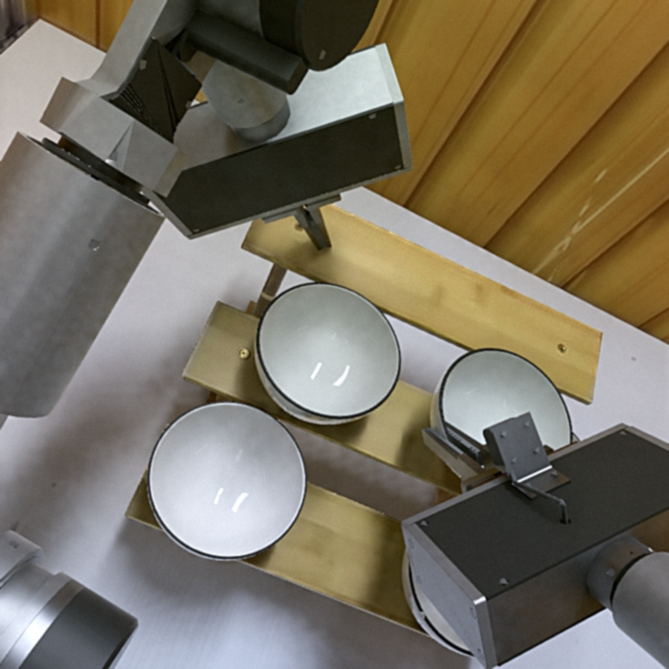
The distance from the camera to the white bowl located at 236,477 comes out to 534 mm.
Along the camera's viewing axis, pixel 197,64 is 257 mm out.
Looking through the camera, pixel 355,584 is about 538 mm away.
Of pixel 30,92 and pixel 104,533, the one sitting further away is pixel 30,92.
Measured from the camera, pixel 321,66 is 242 mm away.
